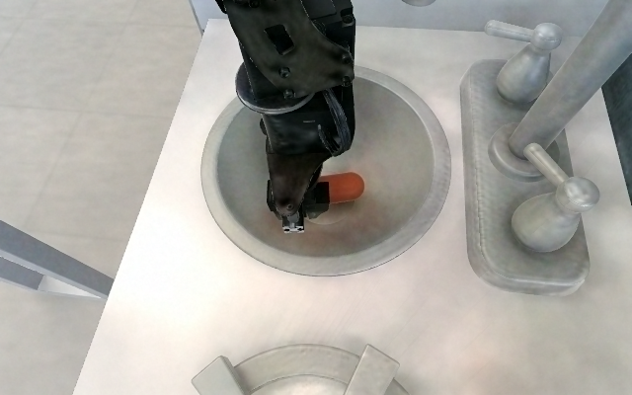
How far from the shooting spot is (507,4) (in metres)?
0.278

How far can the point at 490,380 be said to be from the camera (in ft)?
0.630

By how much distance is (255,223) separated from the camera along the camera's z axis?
10.63 inches

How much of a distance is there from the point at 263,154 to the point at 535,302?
0.206 metres

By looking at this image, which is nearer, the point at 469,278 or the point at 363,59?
the point at 469,278

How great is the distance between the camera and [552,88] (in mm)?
183

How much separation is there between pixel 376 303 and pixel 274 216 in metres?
0.111

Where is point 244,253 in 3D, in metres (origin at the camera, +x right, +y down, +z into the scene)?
(-0.042, 0.033, 0.228)

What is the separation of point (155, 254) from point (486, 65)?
0.248m

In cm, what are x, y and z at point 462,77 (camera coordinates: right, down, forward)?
(10.4, -8.5, 27.6)

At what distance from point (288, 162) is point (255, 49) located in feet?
0.266

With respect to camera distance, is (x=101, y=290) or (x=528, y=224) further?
(x=101, y=290)

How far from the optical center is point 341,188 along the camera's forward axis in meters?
0.283

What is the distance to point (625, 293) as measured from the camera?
8.17 inches

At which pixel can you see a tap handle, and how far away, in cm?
[543, 215], 18.7 cm

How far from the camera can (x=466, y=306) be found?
0.684 feet

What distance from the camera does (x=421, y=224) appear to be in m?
0.229

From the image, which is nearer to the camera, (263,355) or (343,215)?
(263,355)

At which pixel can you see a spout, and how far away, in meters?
(574, 78), 0.170 meters
